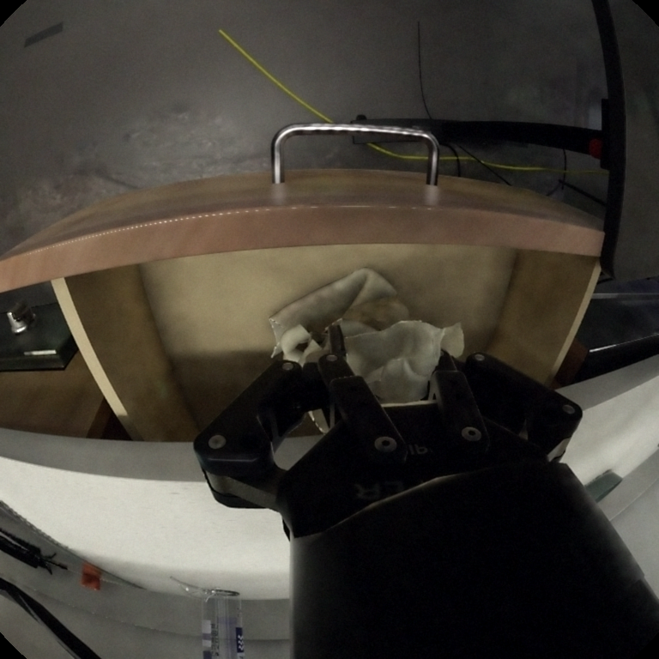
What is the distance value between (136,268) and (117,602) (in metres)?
0.816

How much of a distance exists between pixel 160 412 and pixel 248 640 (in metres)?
0.621

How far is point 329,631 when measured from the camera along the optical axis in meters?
0.030

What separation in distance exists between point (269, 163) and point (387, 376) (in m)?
0.864

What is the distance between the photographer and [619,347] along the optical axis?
0.810ft

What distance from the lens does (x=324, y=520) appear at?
0.061 metres

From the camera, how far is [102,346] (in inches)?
6.74

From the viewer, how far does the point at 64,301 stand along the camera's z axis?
0.451 ft

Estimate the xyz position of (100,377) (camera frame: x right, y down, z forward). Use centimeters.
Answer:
(-15.9, 3.3, 17.2)

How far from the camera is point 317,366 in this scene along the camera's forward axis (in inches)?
5.28

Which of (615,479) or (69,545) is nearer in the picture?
(69,545)

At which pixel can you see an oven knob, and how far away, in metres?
[21,316], 0.253 metres

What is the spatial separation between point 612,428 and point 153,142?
1177 millimetres

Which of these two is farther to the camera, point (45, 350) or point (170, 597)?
point (170, 597)

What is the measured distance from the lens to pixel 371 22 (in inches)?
22.56

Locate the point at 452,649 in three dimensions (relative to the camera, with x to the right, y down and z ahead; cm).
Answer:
(1.4, 3.6, 1.9)

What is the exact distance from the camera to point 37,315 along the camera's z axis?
29.5cm

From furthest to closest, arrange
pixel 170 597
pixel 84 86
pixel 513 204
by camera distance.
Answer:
pixel 84 86 > pixel 170 597 > pixel 513 204
